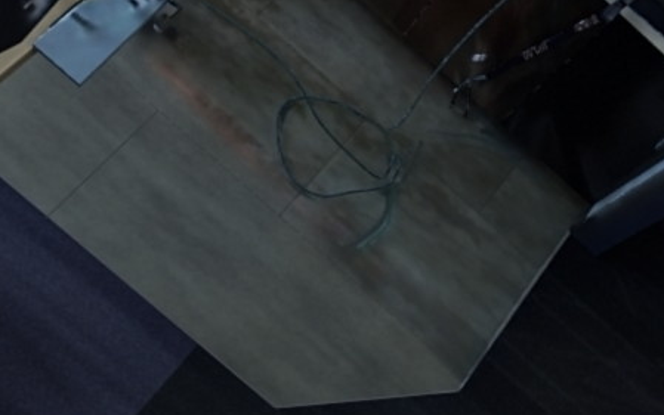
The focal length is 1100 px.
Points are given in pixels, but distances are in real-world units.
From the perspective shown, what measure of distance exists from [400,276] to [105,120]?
3.182 ft

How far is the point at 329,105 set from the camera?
345.1 cm

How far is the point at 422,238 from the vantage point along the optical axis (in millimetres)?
3398

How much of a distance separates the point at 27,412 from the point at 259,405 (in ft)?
2.003

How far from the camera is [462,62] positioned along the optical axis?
11.225 feet

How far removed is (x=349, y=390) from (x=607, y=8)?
1278mm

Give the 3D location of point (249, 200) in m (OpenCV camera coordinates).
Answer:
(-0.240, -0.020, 3.264)

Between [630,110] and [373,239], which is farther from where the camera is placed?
[373,239]

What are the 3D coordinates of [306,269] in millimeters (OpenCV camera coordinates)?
(-72, 183, 3247)

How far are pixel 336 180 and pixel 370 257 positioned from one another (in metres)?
0.258

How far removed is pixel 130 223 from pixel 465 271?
1022mm

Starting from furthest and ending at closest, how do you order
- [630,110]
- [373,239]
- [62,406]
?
[373,239], [630,110], [62,406]

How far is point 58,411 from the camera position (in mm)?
2905

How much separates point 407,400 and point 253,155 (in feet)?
2.813

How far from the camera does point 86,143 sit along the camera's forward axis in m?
3.170

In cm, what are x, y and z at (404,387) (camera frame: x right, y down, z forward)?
(21.4, 53.1, 321.7)

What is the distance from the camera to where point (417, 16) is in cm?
340.7

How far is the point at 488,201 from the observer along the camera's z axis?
3.517m

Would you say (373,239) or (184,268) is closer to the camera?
(184,268)

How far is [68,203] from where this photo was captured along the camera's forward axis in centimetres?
309.7

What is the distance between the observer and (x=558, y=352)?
11.204 feet

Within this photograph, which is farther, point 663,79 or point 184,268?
point 184,268

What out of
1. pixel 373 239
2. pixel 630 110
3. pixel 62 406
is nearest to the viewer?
pixel 62 406
